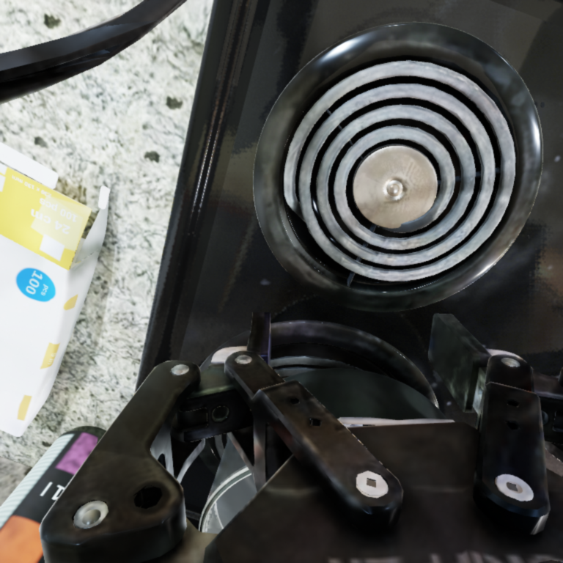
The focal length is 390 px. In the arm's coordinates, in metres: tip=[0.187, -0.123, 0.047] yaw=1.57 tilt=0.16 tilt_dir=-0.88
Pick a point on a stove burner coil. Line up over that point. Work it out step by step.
Stove burner coil: at (394, 207)
Spot straight below the gripper: (342, 241)
Error right in the image ≈ 0.033 m
Error up in the image ≈ 0.027 m
Image right, in the arm's axes = (cos(yaw), sin(yaw)) = (cos(1.57), sin(1.57)) = (0.001, 1.000)
Image up, in the arm's axes = (-sin(yaw), cos(yaw)) = (-1.000, 0.001)
Move = error right × image right + error up × image up = 0.033 × (0.001, 1.000) + 0.027 × (-1.000, 0.001) = (-0.027, 0.033) m
Goal = tip + move = (0.187, -0.123) + (-0.027, 0.033) = (0.160, -0.090) m
Distance to move = √((-0.027)² + 0.033²) = 0.043 m
Lined up before the move (within 0.02 m)? 0.043 ≥ 0.02, so no
